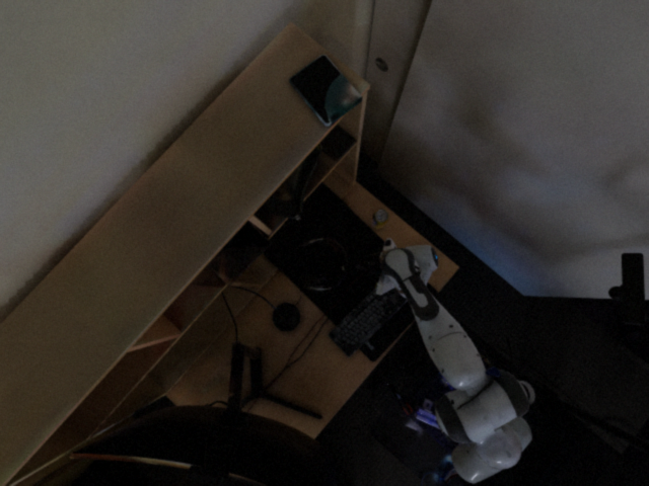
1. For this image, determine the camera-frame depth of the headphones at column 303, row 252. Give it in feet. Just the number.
4.4
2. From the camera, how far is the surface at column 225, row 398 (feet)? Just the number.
4.9
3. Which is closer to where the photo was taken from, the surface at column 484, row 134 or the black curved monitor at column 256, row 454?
black curved monitor at column 256, row 454
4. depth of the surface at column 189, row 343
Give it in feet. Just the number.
4.9
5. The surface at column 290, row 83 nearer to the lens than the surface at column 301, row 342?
Yes.
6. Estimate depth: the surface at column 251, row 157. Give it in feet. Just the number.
2.7
